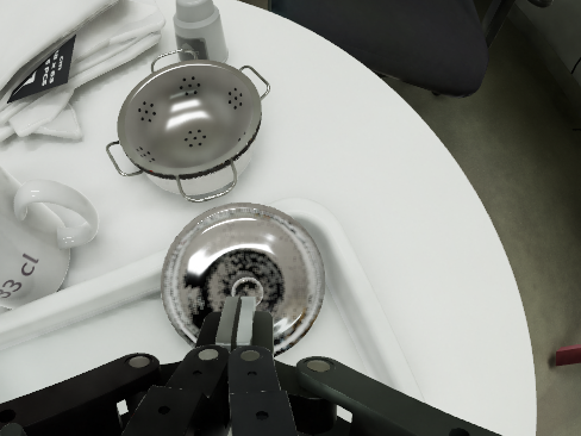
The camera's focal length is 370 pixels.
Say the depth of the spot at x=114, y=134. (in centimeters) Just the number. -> 27.4
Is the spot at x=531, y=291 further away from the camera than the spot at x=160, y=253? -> yes
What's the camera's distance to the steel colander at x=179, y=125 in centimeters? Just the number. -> 26.7
